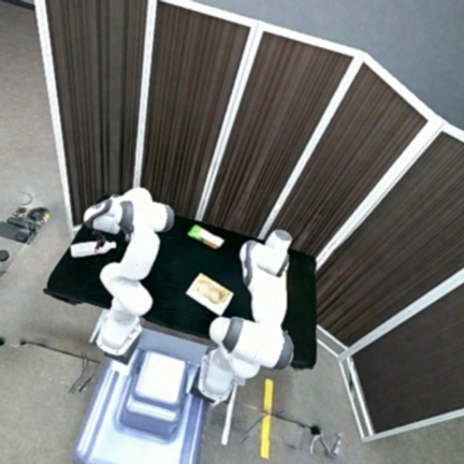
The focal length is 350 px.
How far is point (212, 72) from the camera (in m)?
1.89
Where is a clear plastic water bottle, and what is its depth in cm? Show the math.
Position in the image: (85, 248)
Edges: (71, 251), (112, 245)
Apparent size = √((112 − 71)² + (251 − 245)²) = 41 px
Real size ≈ 21.4 cm
Depth = focal length × real size ÷ apparent size = 350 × 21.4 ÷ 41 = 182.7 cm
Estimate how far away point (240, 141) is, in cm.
218.8
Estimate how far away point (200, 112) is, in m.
2.08
